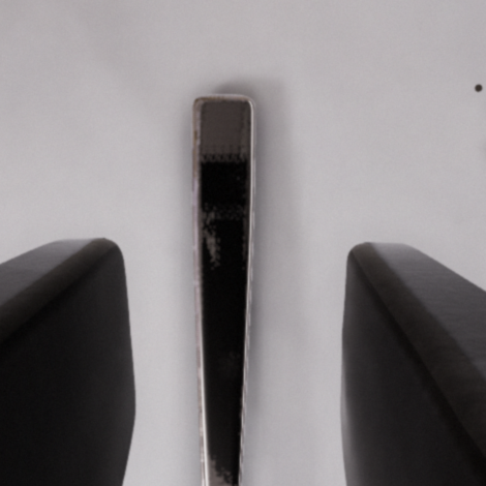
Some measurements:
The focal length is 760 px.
Operator: Does the extended centerline of the gripper come within 0.7in of the spot at (145, 398)?
Robot: no
Operator: Along the hand's own axes, what displacement gets it to the spot at (109, 146), in inches? Answer in a sentence.
Robot: The fingertips will meet the spot at (109, 146) after a gripper-frame move of 0.8in to the left, 0.3in up and 1.9in forward.
Operator: How close are the fingertips to the metal utensil at pixel (225, 171), distance-wise, in inches? Answer in a sentence.
Robot: Right now, the metal utensil at pixel (225, 171) is 1.7in from the gripper tips.
Operator: Work out where to send the fingers, relative to themselves, to reach the spot at (184, 145). Answer in inches. Answer in a sentence.
Robot: The gripper-frame move from the fingertips to the spot at (184, 145) is 0.4in to the left, 0.3in up and 1.9in forward.
Operator: How far must the end effector move forward until its tips are level with the spot at (145, 398), in inches? Answer in a sentence.
Robot: The axial distance from the jaws to the spot at (145, 398) is 1.4in.
